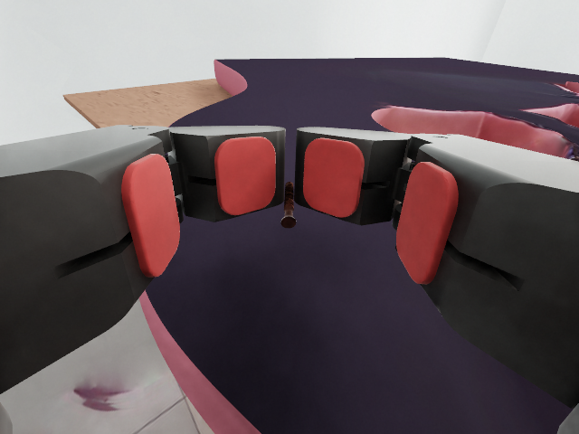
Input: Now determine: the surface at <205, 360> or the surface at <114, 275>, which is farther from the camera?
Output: the surface at <205, 360>
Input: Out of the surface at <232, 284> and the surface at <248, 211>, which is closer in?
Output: the surface at <248, 211>
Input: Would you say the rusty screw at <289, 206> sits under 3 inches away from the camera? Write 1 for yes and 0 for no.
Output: 0
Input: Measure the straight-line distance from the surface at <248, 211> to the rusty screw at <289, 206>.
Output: 0.9 inches
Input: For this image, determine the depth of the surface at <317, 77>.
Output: 29.1 inches
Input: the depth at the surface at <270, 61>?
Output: 39.9 inches
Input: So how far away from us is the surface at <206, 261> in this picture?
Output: 6.5 inches
